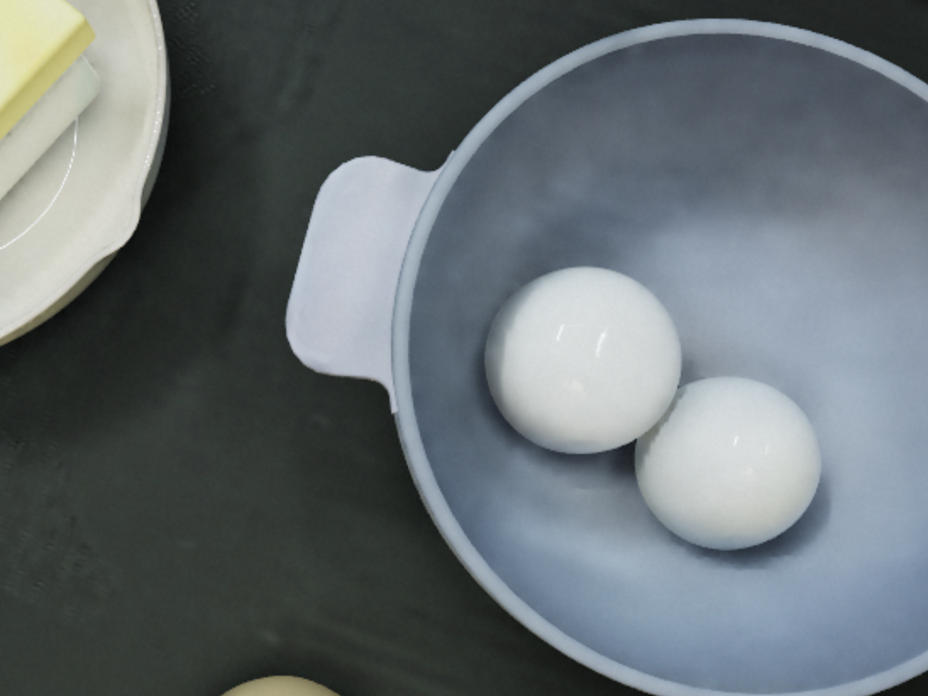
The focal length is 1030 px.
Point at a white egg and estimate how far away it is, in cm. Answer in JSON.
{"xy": [729, 476], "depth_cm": 19.4}
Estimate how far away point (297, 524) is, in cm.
22.5
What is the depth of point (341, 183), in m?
0.181
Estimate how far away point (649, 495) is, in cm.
21.5
